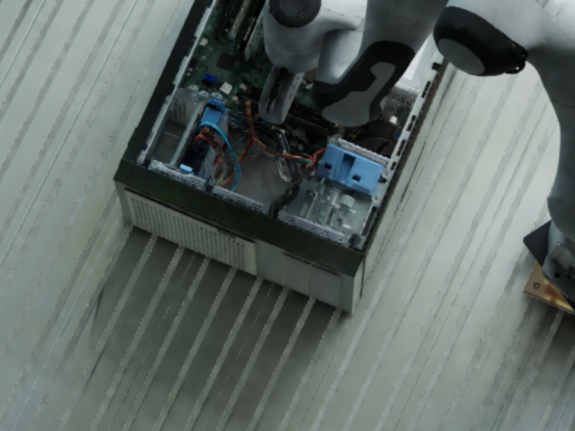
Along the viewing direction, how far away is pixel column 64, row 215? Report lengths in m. about 4.46 m
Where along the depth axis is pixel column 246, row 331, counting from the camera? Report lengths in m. about 4.41 m
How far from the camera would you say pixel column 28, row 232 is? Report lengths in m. about 4.46 m
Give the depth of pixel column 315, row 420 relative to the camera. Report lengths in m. about 4.39 m
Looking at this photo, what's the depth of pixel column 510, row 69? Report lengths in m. about 3.90 m
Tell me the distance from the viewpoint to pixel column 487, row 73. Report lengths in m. about 3.89 m
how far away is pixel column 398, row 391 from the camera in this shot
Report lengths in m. about 4.40 m
